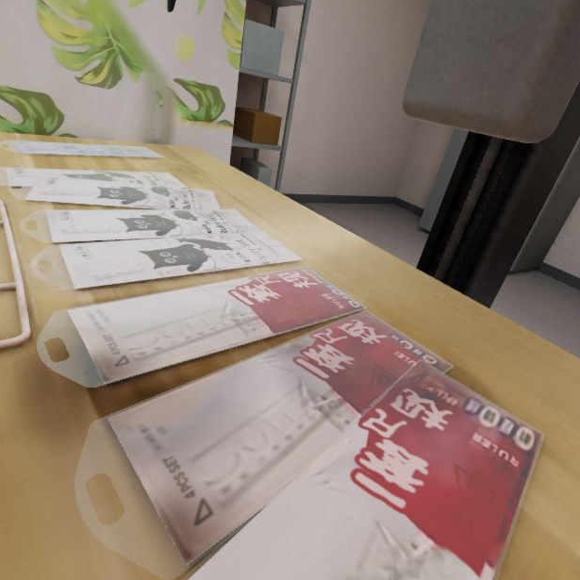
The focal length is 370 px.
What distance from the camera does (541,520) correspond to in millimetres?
173

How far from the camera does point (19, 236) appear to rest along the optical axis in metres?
0.33

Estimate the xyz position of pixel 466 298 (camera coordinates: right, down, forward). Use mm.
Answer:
(186, 9, 382)

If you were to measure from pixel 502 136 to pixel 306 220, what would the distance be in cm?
24.8

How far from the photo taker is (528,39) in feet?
1.11

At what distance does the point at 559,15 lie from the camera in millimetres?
320

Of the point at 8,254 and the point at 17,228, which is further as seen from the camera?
the point at 17,228

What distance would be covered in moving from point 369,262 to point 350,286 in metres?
0.08

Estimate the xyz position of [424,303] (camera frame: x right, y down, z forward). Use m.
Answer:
(0.132, 0.013, 0.354)

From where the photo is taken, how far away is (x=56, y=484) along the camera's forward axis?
0.488ft

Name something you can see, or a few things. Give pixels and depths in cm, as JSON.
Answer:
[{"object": "ruler set packet", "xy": [207, 451], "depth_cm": 16.9}, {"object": "white wire rack", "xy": [22, 308], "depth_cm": 23.2}]

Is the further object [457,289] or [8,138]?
[8,138]

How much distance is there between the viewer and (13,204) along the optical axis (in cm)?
38.2

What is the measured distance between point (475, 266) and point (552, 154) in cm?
17.0

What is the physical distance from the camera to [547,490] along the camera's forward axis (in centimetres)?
18.8

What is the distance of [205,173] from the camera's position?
0.65 metres

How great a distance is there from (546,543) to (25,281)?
346mm

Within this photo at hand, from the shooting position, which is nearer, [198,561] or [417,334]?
[198,561]
